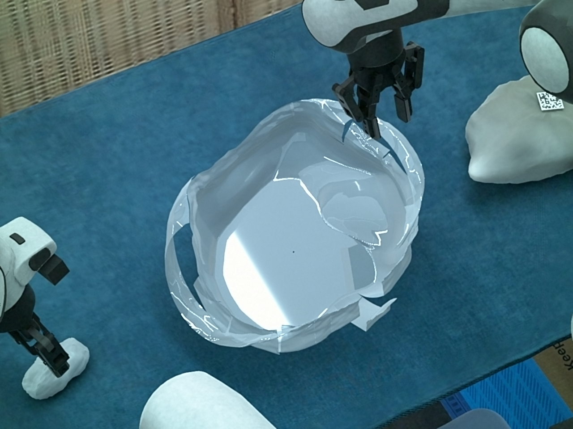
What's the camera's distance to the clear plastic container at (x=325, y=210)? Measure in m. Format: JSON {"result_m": 2.06}
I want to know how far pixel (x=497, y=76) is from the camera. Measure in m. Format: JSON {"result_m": 2.21}
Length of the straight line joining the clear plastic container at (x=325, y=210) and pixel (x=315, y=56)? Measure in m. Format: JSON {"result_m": 0.29}
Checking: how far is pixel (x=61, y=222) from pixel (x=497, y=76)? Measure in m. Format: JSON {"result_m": 0.68}
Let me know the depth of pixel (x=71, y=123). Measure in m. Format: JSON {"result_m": 2.17}
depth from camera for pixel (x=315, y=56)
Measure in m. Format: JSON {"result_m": 2.24}
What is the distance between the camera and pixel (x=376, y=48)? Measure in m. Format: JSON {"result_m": 1.86}
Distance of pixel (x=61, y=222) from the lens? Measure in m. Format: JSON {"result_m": 2.06}
